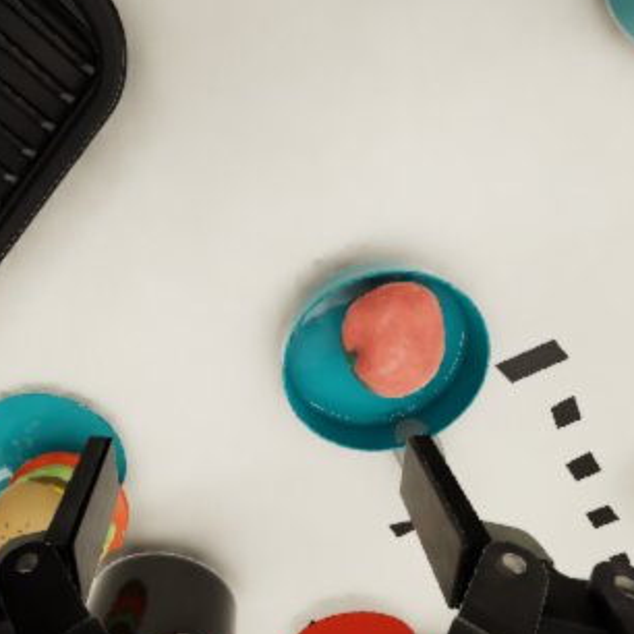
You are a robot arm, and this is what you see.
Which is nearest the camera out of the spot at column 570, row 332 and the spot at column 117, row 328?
That would be the spot at column 117, row 328.

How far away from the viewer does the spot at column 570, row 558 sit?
I'd say 40.5 centimetres.

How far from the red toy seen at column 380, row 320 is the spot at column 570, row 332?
14.2 centimetres

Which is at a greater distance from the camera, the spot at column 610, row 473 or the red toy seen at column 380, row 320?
Farther: the spot at column 610, row 473

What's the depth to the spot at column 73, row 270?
The depth is 24.8 centimetres.

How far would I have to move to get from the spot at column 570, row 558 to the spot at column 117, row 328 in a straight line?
It's about 37.2 centimetres.

